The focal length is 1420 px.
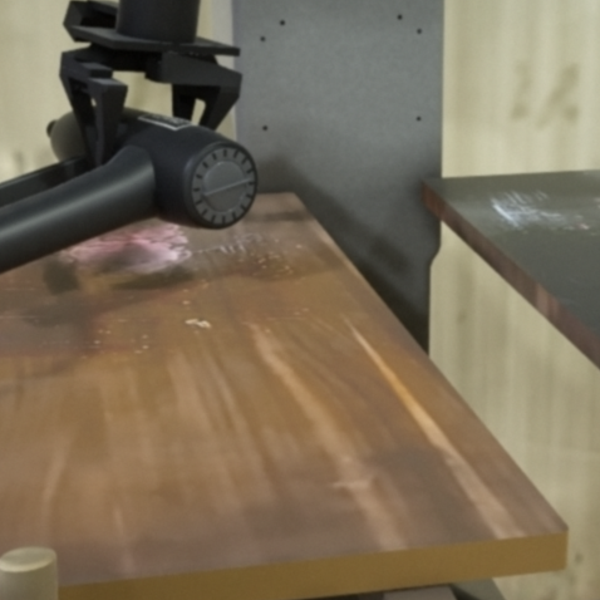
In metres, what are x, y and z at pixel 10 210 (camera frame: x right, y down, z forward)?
(-0.182, -0.056, 0.887)

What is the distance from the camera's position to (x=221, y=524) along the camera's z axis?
25.40 inches

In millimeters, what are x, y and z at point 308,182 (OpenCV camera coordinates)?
(7, -103, 1238)

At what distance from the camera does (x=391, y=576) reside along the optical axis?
0.625 meters

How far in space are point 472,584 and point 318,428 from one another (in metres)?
0.975

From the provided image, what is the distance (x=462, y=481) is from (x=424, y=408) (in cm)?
9.0

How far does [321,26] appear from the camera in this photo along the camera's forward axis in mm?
1197

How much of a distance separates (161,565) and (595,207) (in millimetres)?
631

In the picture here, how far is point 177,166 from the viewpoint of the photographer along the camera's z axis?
3.053 feet

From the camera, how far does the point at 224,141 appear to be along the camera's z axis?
3.071 ft

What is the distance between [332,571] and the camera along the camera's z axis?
2.027 ft

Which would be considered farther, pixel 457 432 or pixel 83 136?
pixel 83 136

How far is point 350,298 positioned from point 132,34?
0.237 m

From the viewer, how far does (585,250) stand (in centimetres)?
102.4

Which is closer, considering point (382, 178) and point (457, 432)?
point (457, 432)

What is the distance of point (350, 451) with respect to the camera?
718 mm

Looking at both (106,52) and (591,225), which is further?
(591,225)
